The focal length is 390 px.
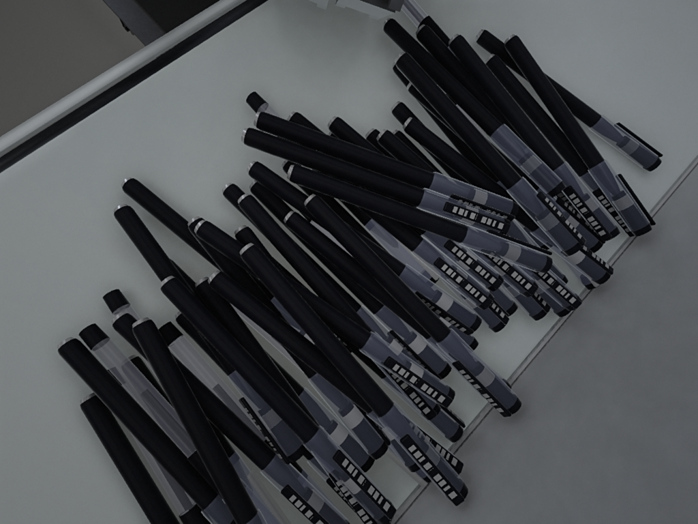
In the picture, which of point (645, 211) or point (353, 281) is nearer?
point (353, 281)

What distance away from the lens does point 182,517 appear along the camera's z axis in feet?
0.593

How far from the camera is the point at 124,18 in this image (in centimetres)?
88.9

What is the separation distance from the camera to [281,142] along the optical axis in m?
0.201

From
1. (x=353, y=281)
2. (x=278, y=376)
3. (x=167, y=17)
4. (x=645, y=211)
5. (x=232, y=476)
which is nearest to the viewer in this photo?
(x=232, y=476)

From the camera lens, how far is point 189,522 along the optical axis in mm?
180

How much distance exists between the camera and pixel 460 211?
208 mm

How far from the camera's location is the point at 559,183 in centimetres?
22.4

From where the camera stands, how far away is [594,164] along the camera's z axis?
246mm

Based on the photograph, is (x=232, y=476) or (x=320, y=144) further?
(x=320, y=144)

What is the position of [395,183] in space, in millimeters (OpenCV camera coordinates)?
(25, -41, 208)

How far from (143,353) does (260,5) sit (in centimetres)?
22.2

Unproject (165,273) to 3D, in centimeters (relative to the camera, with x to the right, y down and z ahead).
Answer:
(-8.8, 0.5, 19.0)

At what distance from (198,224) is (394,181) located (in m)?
0.101

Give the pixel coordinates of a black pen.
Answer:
(264, 220)

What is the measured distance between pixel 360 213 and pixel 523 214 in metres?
0.095

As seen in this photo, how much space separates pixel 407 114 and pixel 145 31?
0.927 meters

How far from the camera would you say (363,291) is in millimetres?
214
